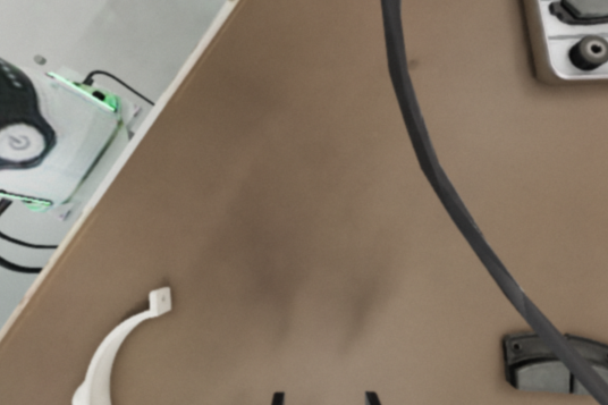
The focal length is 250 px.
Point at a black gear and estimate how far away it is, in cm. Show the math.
Pixel: (583, 58)
Opposite edges: (581, 39), (599, 66)
Size in the image = sqrt((599 - 581)^2 + (66 - 39)^2) = 32 px
Real size ≈ 3.0 cm
Depth = focal length * real size / size in the image = 250 * 3.0 / 32 = 23.4 cm
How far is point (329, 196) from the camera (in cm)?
24.1
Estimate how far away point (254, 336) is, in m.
0.224
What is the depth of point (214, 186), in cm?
24.6
